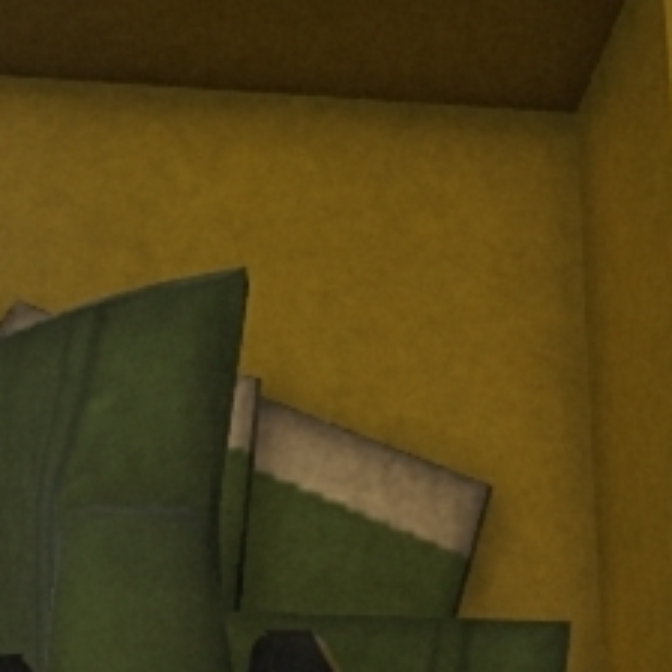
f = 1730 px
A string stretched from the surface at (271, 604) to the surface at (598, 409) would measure 76 mm.
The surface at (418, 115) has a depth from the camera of 373 mm.
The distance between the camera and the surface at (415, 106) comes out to 373 mm.
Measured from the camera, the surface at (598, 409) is 340 mm away.
